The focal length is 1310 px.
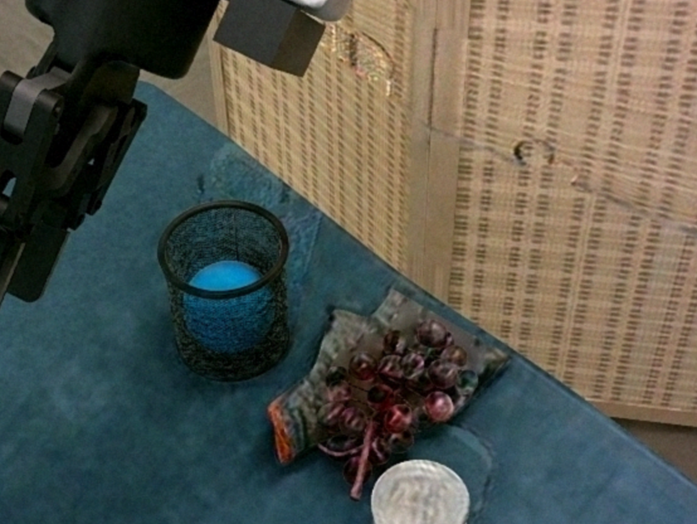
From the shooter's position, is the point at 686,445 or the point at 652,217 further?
the point at 686,445

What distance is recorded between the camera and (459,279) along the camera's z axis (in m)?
1.598

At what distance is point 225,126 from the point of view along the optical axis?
193.1 centimetres

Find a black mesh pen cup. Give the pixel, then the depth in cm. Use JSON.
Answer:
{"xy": [276, 340], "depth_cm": 89.2}

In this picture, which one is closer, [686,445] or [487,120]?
[487,120]

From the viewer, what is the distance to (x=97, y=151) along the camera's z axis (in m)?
0.579

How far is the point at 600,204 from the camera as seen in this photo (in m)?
1.469

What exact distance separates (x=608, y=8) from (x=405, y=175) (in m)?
0.343

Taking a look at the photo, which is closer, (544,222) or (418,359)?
(418,359)

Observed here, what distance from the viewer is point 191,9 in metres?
0.537

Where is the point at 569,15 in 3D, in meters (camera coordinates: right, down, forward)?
(0.215, -0.239, 1.288)

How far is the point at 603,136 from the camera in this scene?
139.5 cm

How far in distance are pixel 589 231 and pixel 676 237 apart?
0.096 metres

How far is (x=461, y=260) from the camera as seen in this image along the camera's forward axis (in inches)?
61.90

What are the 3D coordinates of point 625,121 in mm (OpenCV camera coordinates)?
(288, -146, 1375)

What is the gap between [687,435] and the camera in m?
1.757

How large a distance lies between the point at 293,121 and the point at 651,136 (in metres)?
0.519

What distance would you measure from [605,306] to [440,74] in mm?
402
